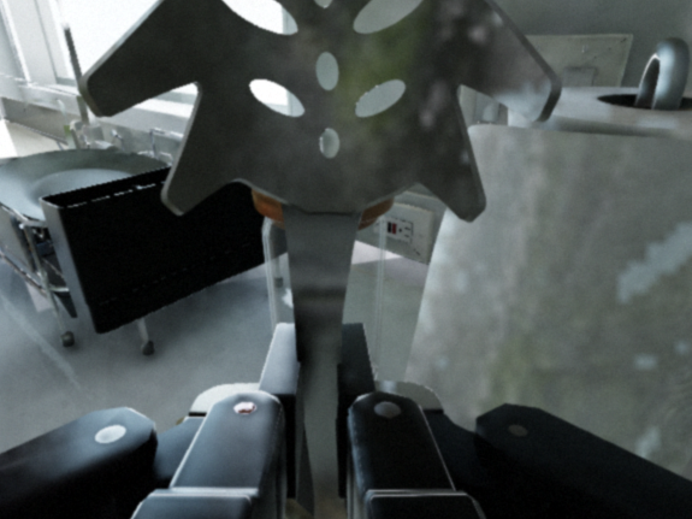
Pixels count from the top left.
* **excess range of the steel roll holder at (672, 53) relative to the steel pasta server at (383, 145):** 8 cm
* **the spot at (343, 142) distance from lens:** 9 cm
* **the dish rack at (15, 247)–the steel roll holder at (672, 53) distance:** 61 cm
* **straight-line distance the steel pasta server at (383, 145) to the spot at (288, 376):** 5 cm
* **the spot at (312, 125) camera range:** 9 cm
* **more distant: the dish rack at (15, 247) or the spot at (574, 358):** The dish rack at (15, 247)
